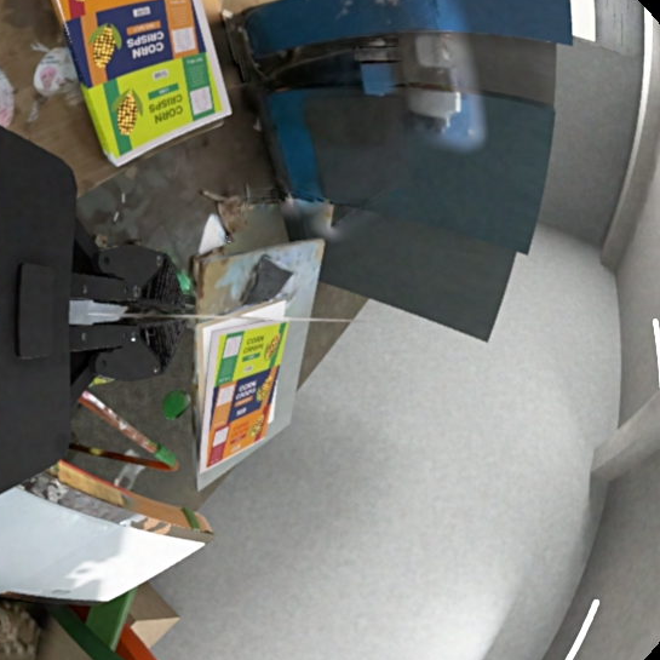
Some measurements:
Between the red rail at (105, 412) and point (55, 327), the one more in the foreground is point (55, 327).
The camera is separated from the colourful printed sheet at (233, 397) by 92.2 centimetres.
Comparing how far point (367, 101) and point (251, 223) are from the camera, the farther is point (251, 223).
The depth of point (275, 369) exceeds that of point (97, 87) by 70.0 centimetres.
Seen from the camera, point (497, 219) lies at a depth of 129.6 centimetres.
